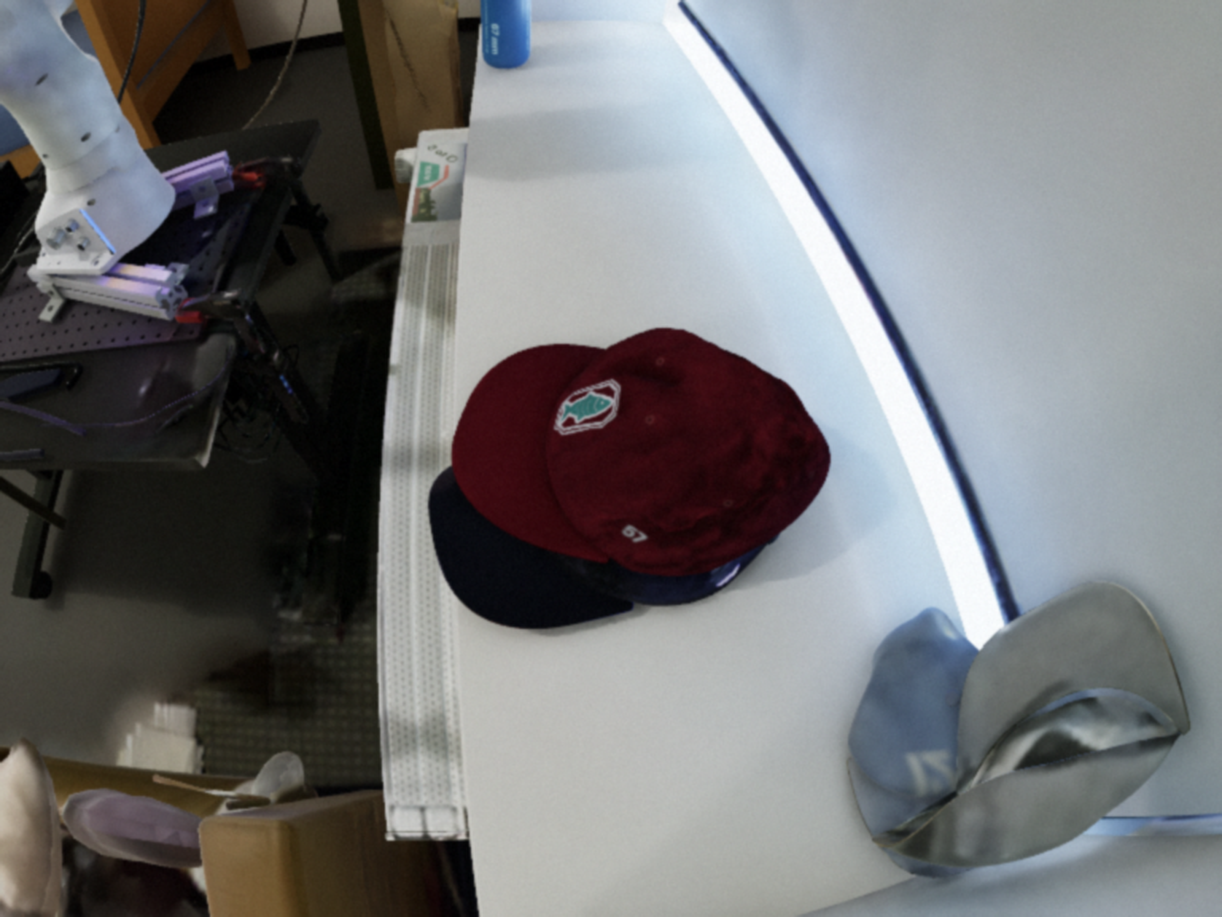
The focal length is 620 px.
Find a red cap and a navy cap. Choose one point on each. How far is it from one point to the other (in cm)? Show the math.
Red cap: pixel (657, 462), depth: about 41.5 cm
Navy cap: pixel (500, 573), depth: about 43.7 cm
Difference across the image: about 13.6 cm
Depth difference = 43.7 - 41.5 = 2.2 cm
Distance = sqrt(difference across the image^2 + depth difference^2) = sqrt(13.6^2 + 2.2^2) = 13.8 cm
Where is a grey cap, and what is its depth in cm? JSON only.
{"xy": [1082, 734], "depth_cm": 32.9}
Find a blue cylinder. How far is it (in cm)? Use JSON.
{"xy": [508, 21], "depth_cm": 71.9}
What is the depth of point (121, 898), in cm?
50.4
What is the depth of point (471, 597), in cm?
43.2
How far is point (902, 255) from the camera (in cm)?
52.1
